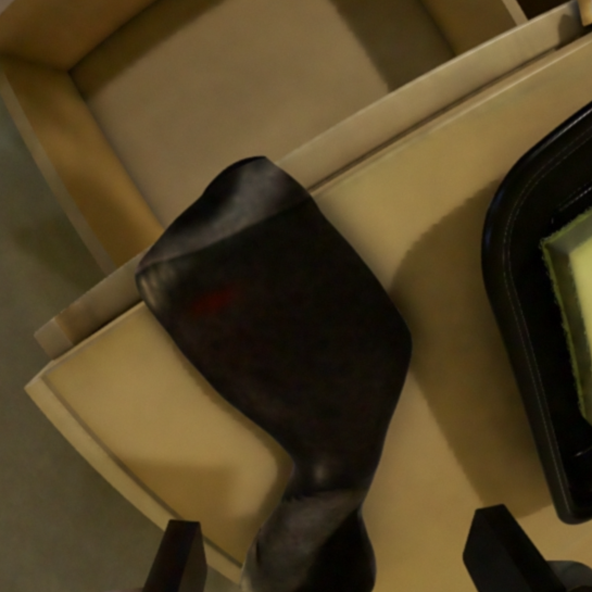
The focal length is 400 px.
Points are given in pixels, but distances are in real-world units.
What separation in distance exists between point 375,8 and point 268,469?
35.7cm

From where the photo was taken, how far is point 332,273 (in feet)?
0.45

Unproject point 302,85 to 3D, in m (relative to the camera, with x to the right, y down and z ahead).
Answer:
(0.006, -0.177, 0.300)

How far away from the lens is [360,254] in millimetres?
151

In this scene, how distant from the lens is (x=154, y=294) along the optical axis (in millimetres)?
143

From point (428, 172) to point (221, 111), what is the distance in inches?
9.14

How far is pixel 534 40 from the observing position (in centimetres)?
14.6

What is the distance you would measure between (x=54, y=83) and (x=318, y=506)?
1.186 ft

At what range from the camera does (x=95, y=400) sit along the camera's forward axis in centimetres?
17.7

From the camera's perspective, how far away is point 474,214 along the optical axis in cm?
14.5

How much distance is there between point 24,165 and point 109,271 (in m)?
0.25

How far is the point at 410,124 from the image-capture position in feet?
0.54

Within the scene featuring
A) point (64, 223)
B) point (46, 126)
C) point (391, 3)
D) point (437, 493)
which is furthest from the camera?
point (64, 223)

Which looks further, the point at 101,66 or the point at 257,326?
the point at 101,66

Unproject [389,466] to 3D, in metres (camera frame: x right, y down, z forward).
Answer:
(0.048, 0.090, 0.190)

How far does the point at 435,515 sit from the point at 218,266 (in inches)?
7.81

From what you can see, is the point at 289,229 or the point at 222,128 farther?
the point at 222,128

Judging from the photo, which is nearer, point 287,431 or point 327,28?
point 287,431

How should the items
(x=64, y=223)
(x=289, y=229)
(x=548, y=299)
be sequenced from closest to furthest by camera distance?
(x=289, y=229) → (x=548, y=299) → (x=64, y=223)

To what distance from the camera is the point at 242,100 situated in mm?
305

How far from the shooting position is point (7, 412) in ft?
0.76

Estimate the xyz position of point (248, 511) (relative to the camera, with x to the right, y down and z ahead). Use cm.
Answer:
(-2.6, 12.4, 20.3)

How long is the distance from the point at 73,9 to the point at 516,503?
470 mm
